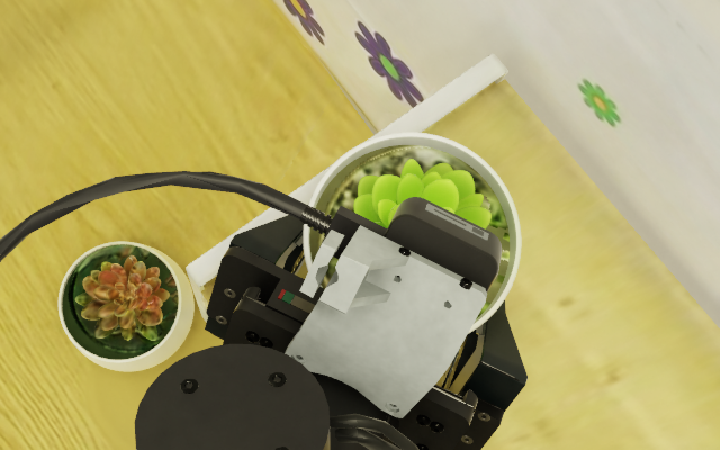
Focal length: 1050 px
Operator: If I'm looking through this camera, how far away is point (407, 217)?
A) 3.839 m B) 0.368 m C) 1.757 m D) 0.804 m
Robot: B) 0.368 m
Operator: Do you think point (452, 174) or the red green succulent near (144, 322) is closer to the camera?
A) point (452, 174) B) the red green succulent near (144, 322)
Robot: A) point (452, 174)
Operator: Please report the distance between the lens and point (123, 370).
A) 0.805 m B) 1.407 m C) 2.460 m
Robot: A) 0.805 m
Operator: Tell me how far into the scene point (577, 359) sits, measured from the camera.
A) 0.118 m B) 0.528 m C) 0.250 m
Robot: B) 0.528 m
Operator: I'd like to know which is nearer the camera: point (428, 417) or point (162, 309).
A) point (162, 309) B) point (428, 417)
Robot: B) point (428, 417)
Operator: Camera distance of point (356, 190)?
A) 0.455 m B) 0.892 m C) 1.749 m
Robot: A) 0.455 m
Operator: How far is point (162, 309) located from the red green succulent near (144, 322)?
A) 0.092 m B) 0.058 m C) 0.022 m D) 0.036 m
Robot: C) 0.022 m
